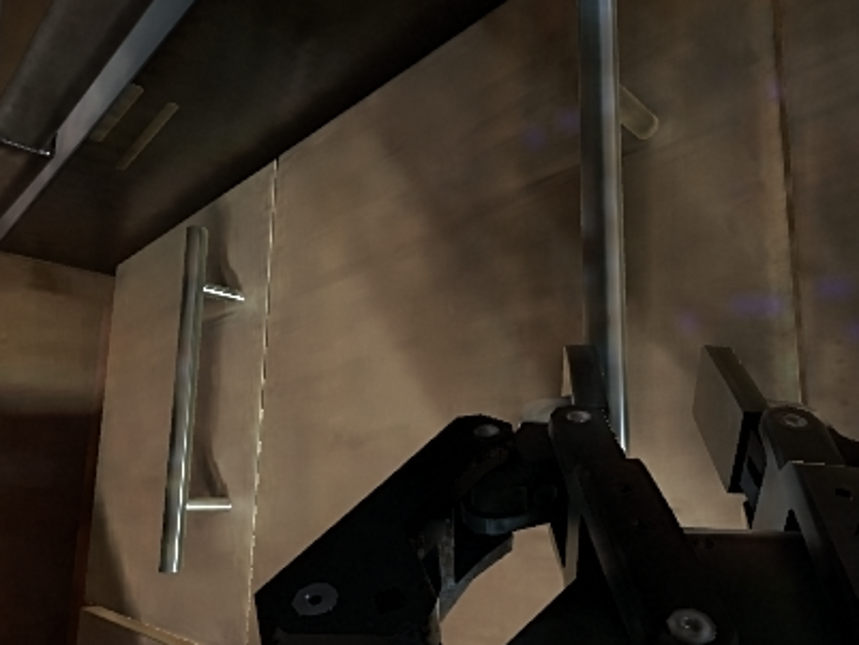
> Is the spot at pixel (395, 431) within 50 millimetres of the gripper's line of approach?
no
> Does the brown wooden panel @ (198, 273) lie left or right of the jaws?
left
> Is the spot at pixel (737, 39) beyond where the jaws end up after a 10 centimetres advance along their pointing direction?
no
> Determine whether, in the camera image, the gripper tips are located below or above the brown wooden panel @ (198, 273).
below
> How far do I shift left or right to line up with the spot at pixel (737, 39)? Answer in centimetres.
3.2 centimetres right
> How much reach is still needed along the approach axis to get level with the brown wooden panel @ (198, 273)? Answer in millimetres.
209 millimetres
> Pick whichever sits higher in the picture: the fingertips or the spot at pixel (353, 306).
the spot at pixel (353, 306)
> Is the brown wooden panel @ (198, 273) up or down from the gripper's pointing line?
down
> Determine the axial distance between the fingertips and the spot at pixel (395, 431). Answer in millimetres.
85 millimetres
